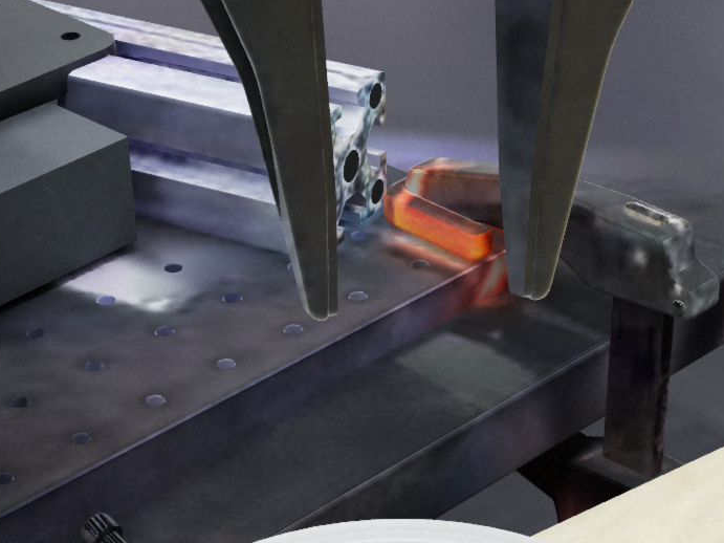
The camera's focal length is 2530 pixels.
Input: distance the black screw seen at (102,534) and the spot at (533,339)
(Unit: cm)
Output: 15
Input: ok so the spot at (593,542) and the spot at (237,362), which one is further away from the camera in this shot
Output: spot at (237,362)
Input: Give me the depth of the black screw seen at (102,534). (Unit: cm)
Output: 63
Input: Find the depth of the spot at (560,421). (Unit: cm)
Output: 72
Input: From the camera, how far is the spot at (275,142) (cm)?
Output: 26
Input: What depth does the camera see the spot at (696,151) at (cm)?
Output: 83
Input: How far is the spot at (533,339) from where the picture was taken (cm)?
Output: 72
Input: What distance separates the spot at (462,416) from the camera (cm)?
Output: 69
